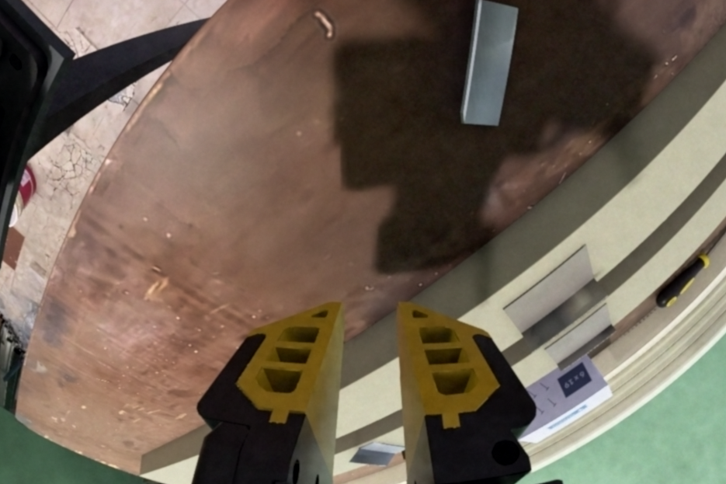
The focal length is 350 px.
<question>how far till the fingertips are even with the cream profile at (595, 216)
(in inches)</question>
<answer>Roughly 2.6 inches</answer>
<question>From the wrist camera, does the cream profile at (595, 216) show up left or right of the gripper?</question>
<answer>Right</answer>
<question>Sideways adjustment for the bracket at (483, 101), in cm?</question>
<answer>5.7 centimetres right</answer>
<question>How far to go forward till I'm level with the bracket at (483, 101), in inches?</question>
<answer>Roughly 3.3 inches</answer>
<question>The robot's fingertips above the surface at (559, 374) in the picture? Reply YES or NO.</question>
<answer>YES</answer>
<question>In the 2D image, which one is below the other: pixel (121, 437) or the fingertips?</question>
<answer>Pixel (121, 437)</answer>
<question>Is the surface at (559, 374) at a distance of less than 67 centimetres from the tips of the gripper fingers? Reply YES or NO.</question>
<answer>YES</answer>
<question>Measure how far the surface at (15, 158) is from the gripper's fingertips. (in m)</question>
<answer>Roughly 0.218 metres</answer>
